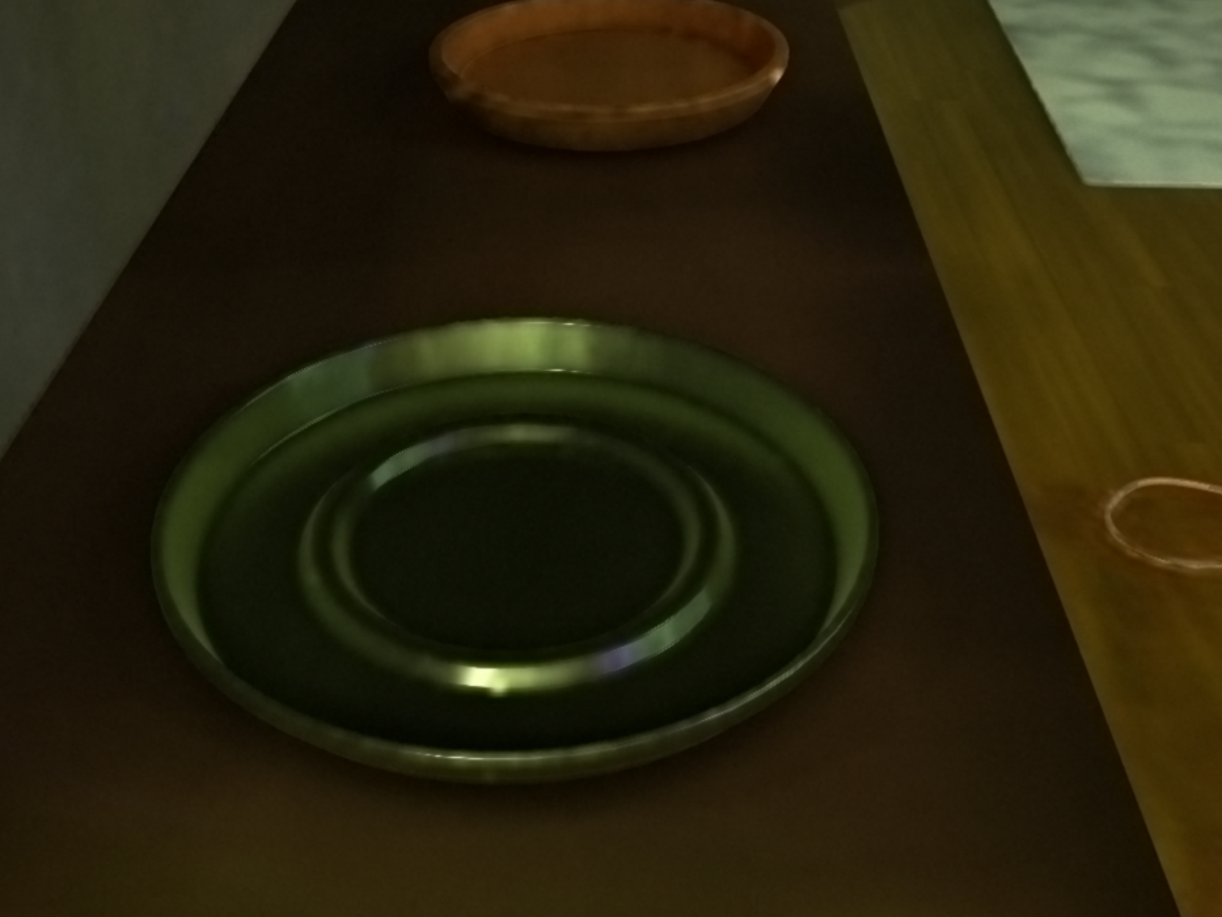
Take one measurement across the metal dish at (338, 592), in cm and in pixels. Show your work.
Actual size ≈ 20.2 cm
Edges: (151, 550), (876, 550)
Size in pixels = 876 - 151 = 725 px
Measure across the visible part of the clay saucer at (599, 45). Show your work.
Actual size ≈ 17.0 cm
Edges: (430, 70), (784, 70)
Size in pixels = 784 - 430 = 354 px
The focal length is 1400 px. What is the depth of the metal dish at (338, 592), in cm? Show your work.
Depth = focal length · actual size / size in pixels = 1400 · 20.2 / 725 = 39.0 cm
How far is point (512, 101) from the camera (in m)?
0.642
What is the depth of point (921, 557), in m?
0.404
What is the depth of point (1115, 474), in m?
1.141
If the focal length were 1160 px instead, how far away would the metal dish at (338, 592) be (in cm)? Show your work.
Depth = focal length · actual size / size in pixels = 1160 · 20.2 / 725 = 32.3 cm
